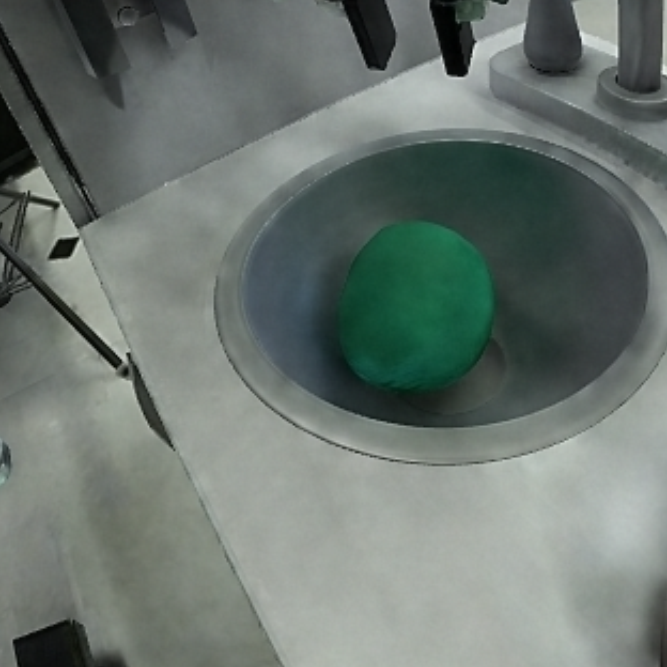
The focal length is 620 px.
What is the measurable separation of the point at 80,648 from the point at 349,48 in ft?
1.70

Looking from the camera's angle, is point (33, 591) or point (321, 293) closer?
point (321, 293)

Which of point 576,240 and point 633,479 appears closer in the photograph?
point 633,479

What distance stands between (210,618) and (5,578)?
26.0 centimetres

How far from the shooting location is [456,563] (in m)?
0.14

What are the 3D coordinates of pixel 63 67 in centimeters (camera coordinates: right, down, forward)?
(-10.7, -11.0, 21.8)

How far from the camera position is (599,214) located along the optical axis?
0.23 m

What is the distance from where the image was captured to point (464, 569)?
0.14 metres

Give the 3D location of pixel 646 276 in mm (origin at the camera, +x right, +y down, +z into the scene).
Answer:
(106, -18, 189)

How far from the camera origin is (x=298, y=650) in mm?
131

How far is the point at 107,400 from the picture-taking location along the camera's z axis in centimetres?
76.3

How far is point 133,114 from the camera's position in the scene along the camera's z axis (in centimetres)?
24.8

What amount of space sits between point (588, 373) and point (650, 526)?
0.09 meters

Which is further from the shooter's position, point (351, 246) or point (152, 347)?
point (351, 246)

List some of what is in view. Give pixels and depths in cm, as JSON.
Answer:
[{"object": "green ball", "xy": [445, 306], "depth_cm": 21.0}, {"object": "toy tap knob", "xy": [550, 26], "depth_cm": 24.2}]

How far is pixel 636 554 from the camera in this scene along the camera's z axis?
13.2 centimetres

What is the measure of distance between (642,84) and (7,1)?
0.836ft

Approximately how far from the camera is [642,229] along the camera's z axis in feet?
0.66
